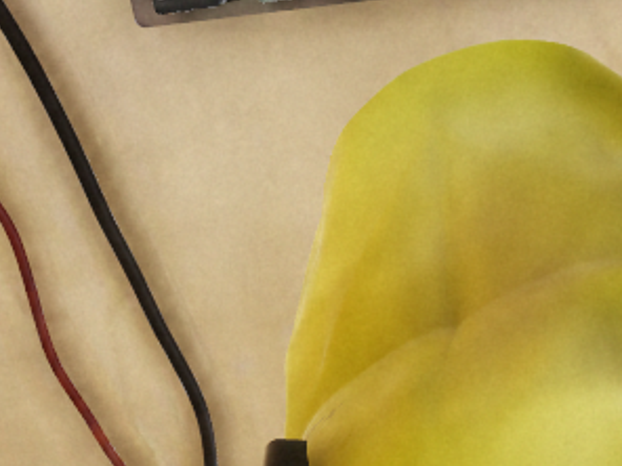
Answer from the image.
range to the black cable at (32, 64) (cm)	32.2
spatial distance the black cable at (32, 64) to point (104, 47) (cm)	1.9
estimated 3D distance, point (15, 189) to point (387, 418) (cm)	23.5
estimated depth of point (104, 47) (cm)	32.6
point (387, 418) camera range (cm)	14.1
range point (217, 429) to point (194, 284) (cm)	6.0
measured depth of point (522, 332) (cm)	14.3
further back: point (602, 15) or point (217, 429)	point (217, 429)
